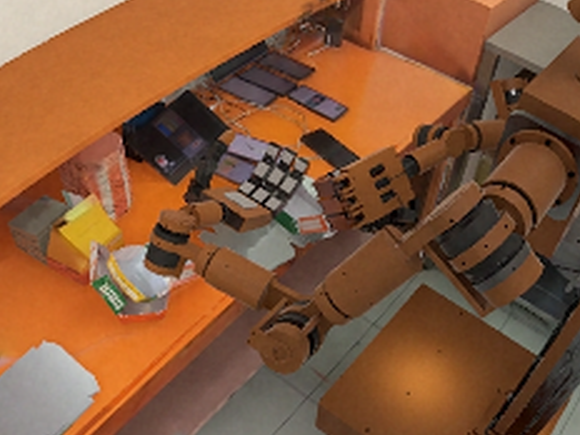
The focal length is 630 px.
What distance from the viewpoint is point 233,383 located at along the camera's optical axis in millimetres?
2018

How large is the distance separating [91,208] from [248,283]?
420 millimetres

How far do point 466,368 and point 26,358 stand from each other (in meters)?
1.275

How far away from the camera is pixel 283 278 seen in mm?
2334

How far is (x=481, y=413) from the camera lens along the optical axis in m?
1.728

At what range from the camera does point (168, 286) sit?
1.262 metres

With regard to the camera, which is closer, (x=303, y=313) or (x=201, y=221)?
(x=303, y=313)

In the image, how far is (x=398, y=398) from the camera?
5.769ft

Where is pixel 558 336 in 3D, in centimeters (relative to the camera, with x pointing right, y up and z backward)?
(59.2, -25.1, -128.4)

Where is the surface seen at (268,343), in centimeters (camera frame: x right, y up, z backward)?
(-3.2, -18.9, -93.3)

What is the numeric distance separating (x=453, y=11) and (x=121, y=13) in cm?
94.9

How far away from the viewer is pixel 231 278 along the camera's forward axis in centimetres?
105.2

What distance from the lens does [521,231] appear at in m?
0.852

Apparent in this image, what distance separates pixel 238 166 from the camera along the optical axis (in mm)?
1575

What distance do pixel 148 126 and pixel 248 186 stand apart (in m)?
0.338

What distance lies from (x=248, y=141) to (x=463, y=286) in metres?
0.912

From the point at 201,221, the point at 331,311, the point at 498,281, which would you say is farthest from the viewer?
the point at 201,221

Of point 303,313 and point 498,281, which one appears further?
point 303,313

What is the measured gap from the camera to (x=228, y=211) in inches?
49.23

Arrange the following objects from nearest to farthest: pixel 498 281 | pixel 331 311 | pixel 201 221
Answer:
pixel 498 281
pixel 331 311
pixel 201 221

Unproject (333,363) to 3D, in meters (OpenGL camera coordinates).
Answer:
(0.154, -0.516, -2.187)

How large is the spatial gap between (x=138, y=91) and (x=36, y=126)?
223 millimetres
